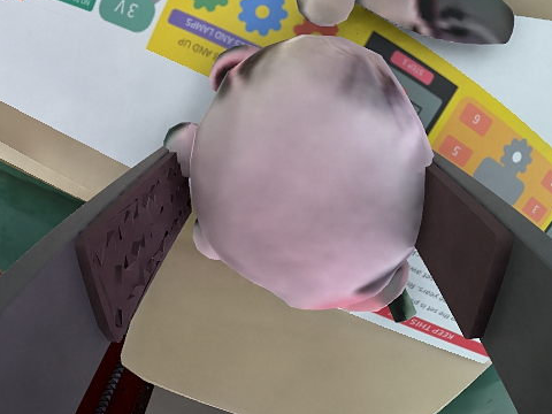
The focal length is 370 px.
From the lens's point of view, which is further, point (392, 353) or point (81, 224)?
point (392, 353)

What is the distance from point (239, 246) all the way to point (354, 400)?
0.456 ft

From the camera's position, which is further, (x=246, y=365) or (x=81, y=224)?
(x=246, y=365)

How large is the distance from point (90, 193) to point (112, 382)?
0.535 m

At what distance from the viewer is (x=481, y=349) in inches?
5.91

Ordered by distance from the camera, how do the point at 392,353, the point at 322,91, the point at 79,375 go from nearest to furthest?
the point at 79,375
the point at 322,91
the point at 392,353

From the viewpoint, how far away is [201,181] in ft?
0.261

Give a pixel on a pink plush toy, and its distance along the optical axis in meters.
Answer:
(307, 130), 0.068 meters

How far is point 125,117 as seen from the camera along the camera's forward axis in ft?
0.379

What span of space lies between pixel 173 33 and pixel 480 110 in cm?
10.2

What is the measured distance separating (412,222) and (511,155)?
0.070 metres

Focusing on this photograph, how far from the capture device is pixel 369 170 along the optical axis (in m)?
0.068

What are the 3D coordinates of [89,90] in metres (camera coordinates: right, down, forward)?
(-0.065, -0.041, 0.112)

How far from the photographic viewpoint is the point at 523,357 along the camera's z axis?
0.038 m

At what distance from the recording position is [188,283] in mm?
144

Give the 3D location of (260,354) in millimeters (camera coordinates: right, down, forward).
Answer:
(-8, 68, 159)

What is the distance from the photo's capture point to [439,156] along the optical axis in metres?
0.077

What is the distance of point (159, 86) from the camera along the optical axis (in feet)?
0.363
